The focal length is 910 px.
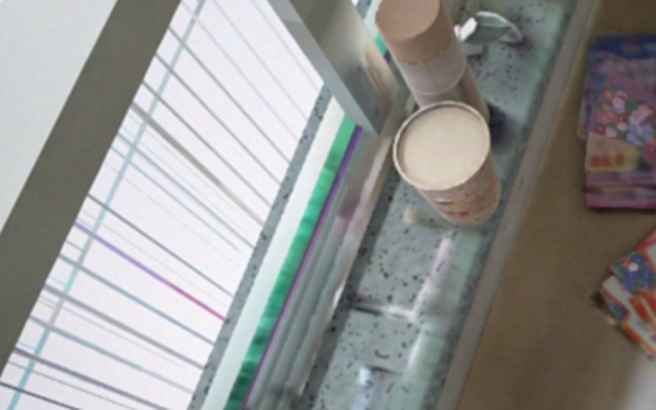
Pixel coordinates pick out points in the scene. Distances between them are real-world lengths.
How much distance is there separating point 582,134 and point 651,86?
0.10m

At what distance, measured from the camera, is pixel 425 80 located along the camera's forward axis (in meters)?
0.86

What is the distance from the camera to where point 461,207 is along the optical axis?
0.88 m

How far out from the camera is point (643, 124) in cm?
108.6

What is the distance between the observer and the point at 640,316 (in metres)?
0.99

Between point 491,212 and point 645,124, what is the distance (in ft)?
0.96

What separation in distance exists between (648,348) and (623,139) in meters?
0.26

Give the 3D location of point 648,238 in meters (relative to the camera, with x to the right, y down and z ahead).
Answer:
(0.372, 0.038, 1.025)

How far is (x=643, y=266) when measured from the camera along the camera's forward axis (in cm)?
101.5

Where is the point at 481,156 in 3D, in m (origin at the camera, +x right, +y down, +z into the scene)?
(0.143, -0.045, 0.839)

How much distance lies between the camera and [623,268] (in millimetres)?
1023

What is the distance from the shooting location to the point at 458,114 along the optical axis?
867 mm

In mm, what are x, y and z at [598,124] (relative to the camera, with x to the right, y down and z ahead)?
(336, -100, 1108)

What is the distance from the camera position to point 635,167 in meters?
1.07

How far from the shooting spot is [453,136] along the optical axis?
859mm
